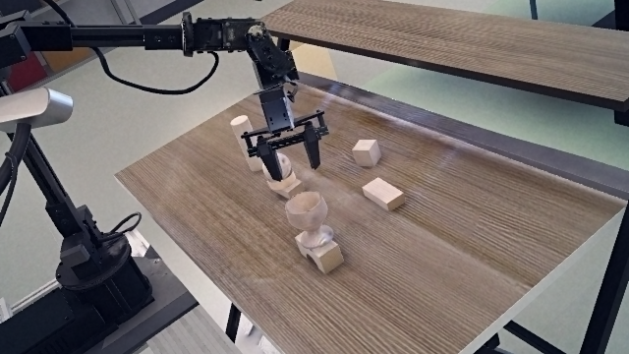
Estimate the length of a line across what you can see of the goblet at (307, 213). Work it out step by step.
True size ≈ 7.3 cm
Edges: (300, 192), (319, 248)
Size in the image = √((319 − 300)² + (248 − 192)²) = 59 px
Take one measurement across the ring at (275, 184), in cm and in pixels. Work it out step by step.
True size ≈ 4.0 cm
Edges: (270, 185), (294, 175)
Size in the image = √((294 − 270)² + (185 − 175)²) = 26 px
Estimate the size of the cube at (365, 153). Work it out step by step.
True size ≈ 4.4 cm
Edges: (353, 153), (381, 153)
Size in the image = 381 − 353 = 28 px
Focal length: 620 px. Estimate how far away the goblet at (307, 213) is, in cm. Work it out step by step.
Distance = focal length × true size / size in the image = 620 × 7.3 / 59 = 76.7 cm
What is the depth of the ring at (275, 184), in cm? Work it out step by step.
Distance = focal length × true size / size in the image = 620 × 4.0 / 26 = 95.4 cm
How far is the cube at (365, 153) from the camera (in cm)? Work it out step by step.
Distance = focal length × true size / size in the image = 620 × 4.4 / 28 = 97.4 cm
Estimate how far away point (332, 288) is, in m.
0.742
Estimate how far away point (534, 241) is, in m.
0.701
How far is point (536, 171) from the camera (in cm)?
80.1
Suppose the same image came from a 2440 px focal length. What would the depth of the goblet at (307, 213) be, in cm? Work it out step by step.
Distance = focal length × true size / size in the image = 2440 × 7.3 / 59 = 301.9 cm
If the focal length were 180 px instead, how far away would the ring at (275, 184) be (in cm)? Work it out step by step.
Distance = focal length × true size / size in the image = 180 × 4.0 / 26 = 27.7 cm
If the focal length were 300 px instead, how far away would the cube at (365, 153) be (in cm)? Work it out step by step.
Distance = focal length × true size / size in the image = 300 × 4.4 / 28 = 47.1 cm
